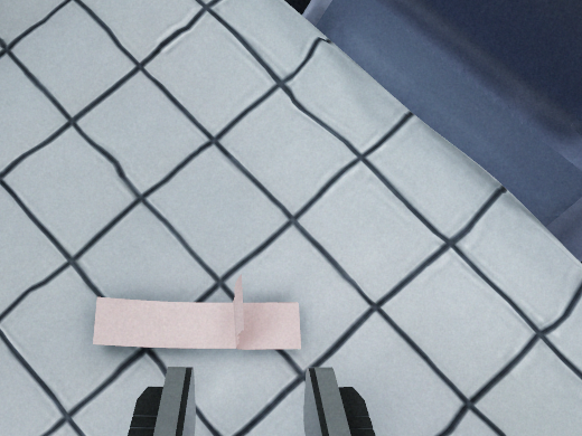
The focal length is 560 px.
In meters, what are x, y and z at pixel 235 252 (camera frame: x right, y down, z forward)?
(-0.023, 0.014, 0.221)

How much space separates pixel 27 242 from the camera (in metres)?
0.22

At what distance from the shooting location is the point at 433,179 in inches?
9.11

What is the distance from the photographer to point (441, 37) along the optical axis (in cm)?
42.0

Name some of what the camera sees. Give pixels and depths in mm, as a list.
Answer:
- paper strips (218, 324): 207 mm
- pink strip (269, 324): 207 mm

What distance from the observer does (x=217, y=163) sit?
0.23 metres

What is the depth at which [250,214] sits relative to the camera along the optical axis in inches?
8.86

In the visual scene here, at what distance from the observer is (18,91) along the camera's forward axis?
0.776 feet

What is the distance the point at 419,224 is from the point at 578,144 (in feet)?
0.77

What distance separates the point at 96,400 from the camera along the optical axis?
202mm

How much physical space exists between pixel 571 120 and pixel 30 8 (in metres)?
0.34

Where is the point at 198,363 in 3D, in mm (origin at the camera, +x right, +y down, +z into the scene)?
(-35, 56, 208)

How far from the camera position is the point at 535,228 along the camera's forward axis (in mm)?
228

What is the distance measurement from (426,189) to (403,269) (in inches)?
1.35
